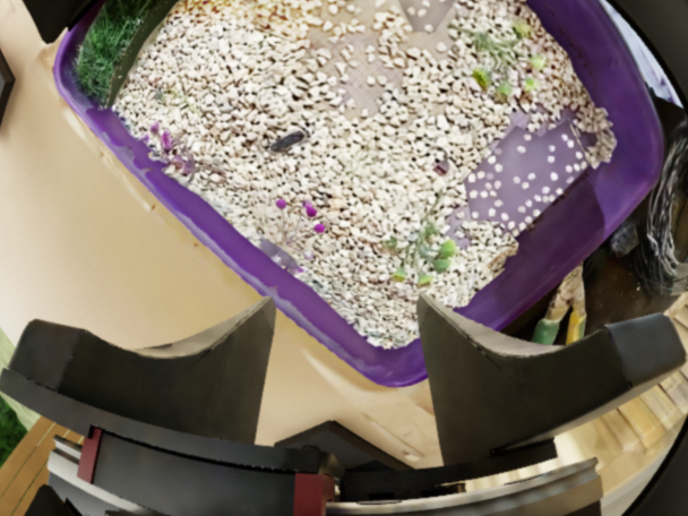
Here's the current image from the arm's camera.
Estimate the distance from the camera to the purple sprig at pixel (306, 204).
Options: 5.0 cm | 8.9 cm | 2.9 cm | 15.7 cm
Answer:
15.7 cm
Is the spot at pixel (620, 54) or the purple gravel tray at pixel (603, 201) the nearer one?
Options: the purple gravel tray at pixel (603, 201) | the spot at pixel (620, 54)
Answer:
the spot at pixel (620, 54)
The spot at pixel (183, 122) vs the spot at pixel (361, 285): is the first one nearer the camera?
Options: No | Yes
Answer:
Yes
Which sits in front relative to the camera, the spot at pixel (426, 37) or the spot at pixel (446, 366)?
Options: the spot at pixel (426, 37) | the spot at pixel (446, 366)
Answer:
the spot at pixel (446, 366)
